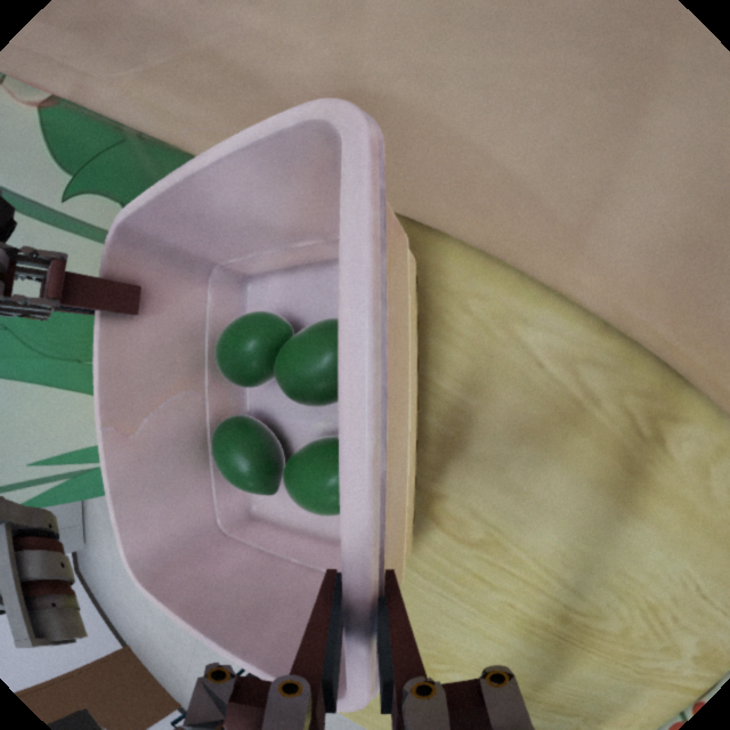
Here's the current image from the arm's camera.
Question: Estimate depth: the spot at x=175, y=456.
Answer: 22.8 cm

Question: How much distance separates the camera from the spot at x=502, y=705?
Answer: 4.1 cm

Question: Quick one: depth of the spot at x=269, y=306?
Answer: 28.2 cm

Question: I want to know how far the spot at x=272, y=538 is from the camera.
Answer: 25.2 cm

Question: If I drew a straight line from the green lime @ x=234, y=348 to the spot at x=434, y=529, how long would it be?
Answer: 22.4 cm

